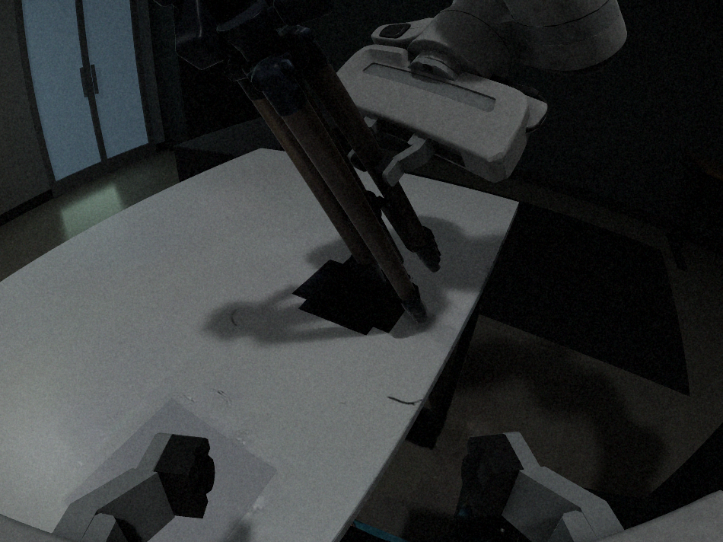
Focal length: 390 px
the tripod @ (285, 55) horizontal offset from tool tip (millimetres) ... left by 27
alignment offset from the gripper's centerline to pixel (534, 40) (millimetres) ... right by 166, then up by 189
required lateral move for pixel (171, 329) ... left
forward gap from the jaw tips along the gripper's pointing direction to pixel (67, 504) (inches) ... 4.5
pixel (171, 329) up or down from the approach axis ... down
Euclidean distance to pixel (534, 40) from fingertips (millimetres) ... 337
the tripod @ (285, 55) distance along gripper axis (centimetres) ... 13.8
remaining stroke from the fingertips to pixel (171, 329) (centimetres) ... 36.8
